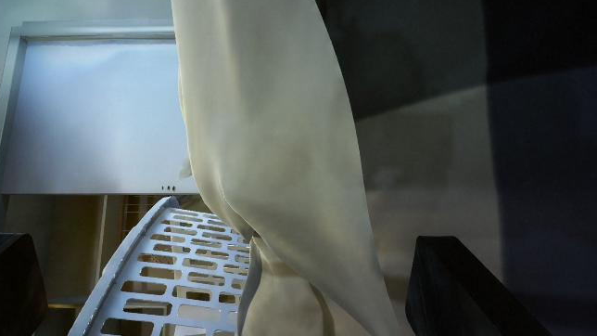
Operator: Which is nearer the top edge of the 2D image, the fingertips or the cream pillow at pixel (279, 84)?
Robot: the cream pillow at pixel (279, 84)
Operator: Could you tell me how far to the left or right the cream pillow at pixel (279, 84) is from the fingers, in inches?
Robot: right by 0.5 in
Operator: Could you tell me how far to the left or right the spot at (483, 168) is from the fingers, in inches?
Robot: right by 3.5 in
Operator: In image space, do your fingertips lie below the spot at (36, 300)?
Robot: no
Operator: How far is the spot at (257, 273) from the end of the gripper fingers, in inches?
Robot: 7.1 in
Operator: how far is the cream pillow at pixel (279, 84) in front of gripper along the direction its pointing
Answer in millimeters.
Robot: 31 mm
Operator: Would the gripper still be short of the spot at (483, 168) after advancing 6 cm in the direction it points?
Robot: no
